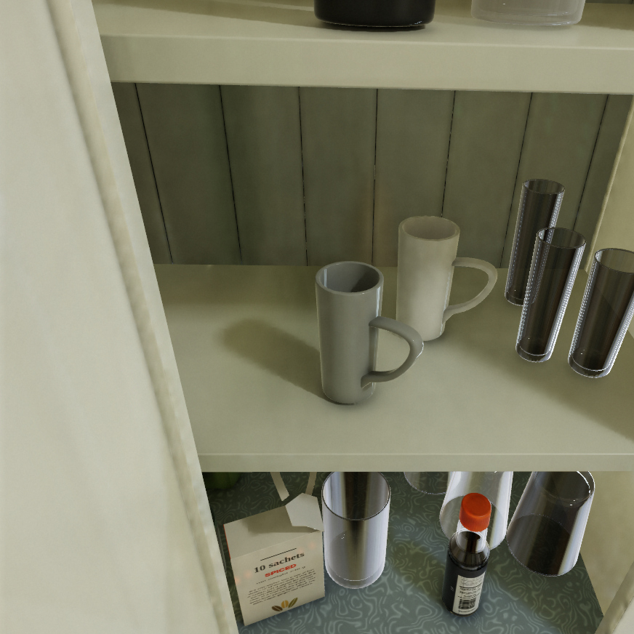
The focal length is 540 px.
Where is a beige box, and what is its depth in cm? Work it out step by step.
Pixel: (288, 544)
Edges: (230, 559), (321, 539)
Span in the image = √((321 - 230)² + (559 - 539)²) = 93 px
Physical span ≈ 9.4 cm
Distance = focal length · physical span / span in the image = 540 · 9.4 / 93 = 54.6 cm
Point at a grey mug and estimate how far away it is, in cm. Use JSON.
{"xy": [352, 301], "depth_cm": 39.7}
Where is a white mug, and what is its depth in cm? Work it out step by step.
Pixel: (425, 293)
Edges: (398, 240), (461, 311)
Span in the image = √((461 - 398)² + (311 - 240)²) = 95 px
Physical span ≈ 9.2 cm
Distance = focal length · physical span / span in the image = 540 · 9.2 / 95 = 52.3 cm
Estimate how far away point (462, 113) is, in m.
0.567
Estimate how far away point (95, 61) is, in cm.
21.4
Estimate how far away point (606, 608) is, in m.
0.615
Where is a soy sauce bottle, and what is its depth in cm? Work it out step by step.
Pixel: (475, 552)
Edges: (445, 565), (485, 573)
Span in the image = √((485 - 445)² + (573 - 565)²) = 41 px
Physical span ≈ 4.3 cm
Distance = focal length · physical span / span in the image = 540 · 4.3 / 41 = 56.6 cm
